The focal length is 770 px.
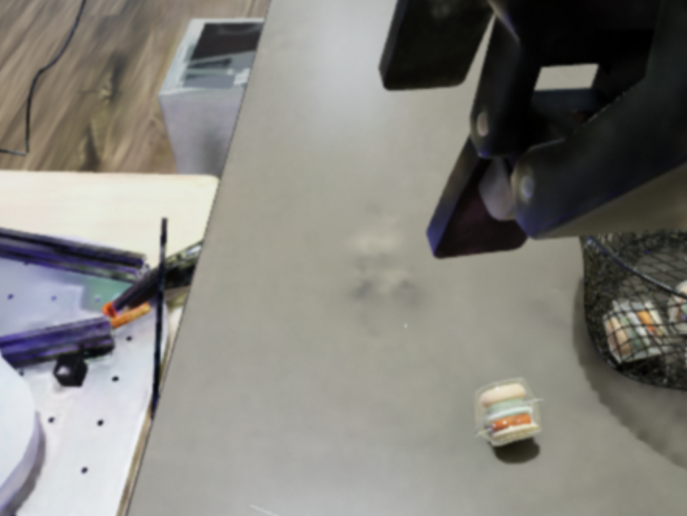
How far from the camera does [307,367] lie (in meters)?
0.48

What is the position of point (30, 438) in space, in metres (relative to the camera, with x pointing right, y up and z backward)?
(-0.224, -0.129, -0.528)

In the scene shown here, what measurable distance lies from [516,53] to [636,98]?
0.105ft

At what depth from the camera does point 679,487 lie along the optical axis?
413 mm

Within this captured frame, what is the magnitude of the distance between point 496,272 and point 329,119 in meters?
0.22

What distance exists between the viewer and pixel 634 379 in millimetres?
461

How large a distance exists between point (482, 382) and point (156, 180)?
43.3 centimetres

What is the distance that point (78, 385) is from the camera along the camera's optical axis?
575mm

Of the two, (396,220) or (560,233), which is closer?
(560,233)

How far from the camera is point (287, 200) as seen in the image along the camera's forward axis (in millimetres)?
590

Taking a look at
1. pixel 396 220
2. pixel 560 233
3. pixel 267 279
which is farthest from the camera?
pixel 396 220

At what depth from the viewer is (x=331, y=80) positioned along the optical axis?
69.9 centimetres

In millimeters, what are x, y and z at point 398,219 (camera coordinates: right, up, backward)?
(40, 28, -570)

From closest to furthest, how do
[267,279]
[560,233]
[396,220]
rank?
1. [560,233]
2. [267,279]
3. [396,220]

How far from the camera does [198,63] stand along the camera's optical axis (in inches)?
51.96

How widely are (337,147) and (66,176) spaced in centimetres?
31.3

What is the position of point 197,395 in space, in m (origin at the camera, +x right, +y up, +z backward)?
(-0.091, -0.085, -0.468)

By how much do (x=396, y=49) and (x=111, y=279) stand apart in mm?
520

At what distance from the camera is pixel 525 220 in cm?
12.3

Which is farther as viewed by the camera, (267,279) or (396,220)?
(396,220)

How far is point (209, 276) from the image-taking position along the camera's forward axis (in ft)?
1.77

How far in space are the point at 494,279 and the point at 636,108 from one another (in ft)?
1.43
